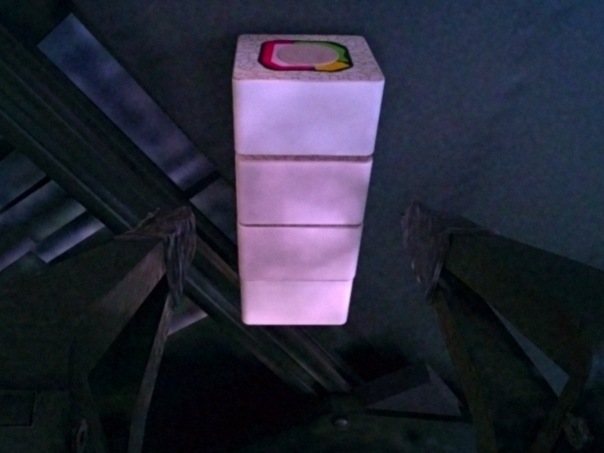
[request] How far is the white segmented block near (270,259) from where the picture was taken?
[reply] ~15.4 centimeters
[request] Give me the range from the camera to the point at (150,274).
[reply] ~11.0 centimeters
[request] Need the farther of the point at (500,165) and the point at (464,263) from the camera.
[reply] the point at (500,165)
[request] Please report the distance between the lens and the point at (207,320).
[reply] ~22.8 centimeters
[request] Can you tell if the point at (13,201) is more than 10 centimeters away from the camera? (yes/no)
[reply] yes
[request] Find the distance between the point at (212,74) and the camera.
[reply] ~15.5 centimeters
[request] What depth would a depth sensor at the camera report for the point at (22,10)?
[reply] ~14.1 centimeters
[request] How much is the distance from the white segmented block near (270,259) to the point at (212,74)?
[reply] ~6.2 centimeters
